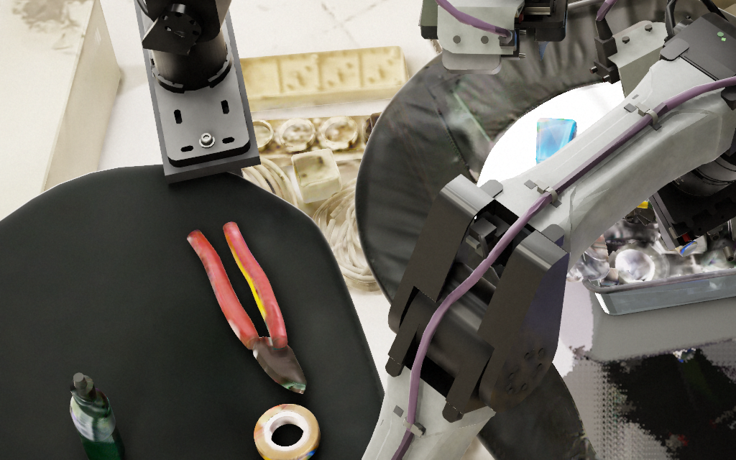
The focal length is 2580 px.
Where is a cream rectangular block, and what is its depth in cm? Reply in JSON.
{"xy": [307, 75], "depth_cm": 266.1}
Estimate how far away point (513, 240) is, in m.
1.598
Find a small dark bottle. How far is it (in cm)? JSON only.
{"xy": [103, 447], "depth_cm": 198.0}
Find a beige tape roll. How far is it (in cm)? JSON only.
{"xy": [305, 446], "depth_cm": 198.5}
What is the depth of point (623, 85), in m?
1.843
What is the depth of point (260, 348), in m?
2.040
